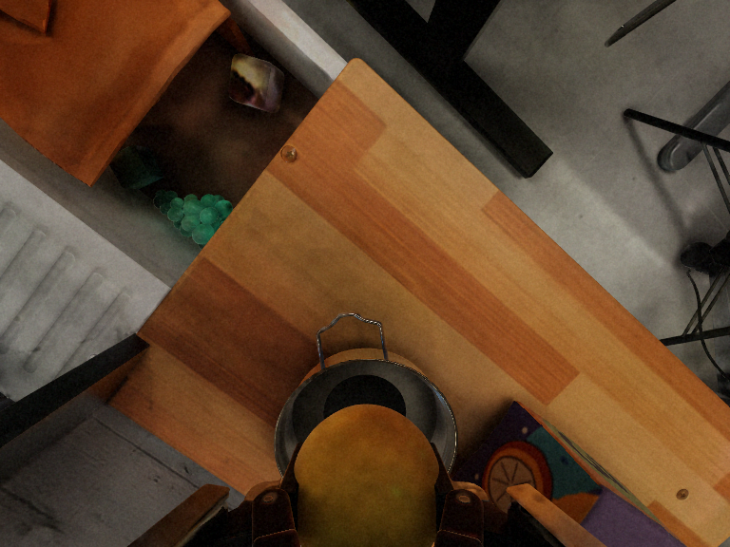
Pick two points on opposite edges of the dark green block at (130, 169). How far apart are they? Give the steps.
Actual size ≈ 3.0 cm
Opposite edges: (116, 177), (153, 158)
Size in the image = √((153 - 116)² + (177 - 158)²) = 42 px
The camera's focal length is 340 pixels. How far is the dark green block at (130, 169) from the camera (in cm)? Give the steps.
Distance = focal length · actual size / size in the image = 340 · 3.0 / 42 = 24.3 cm
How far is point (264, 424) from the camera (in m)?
0.21
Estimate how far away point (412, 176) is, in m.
0.19
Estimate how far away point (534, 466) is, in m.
0.17
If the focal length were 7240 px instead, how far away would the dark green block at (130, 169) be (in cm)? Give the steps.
Distance = focal length · actual size / size in the image = 7240 · 3.0 / 42 = 517.1 cm
